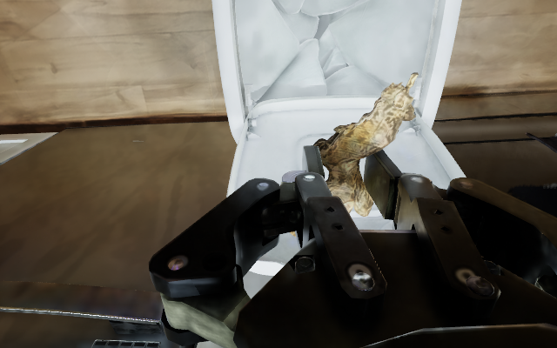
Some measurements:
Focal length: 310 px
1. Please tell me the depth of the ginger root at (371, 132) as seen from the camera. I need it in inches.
Approx. 5.7 inches
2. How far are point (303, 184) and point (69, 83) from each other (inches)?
Approx. 46.5 inches
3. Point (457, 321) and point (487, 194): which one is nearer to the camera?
Point (457, 321)
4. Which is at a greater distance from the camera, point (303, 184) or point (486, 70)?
Point (486, 70)
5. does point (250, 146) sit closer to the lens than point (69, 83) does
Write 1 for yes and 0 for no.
1
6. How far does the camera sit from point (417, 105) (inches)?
Approx. 18.3 inches
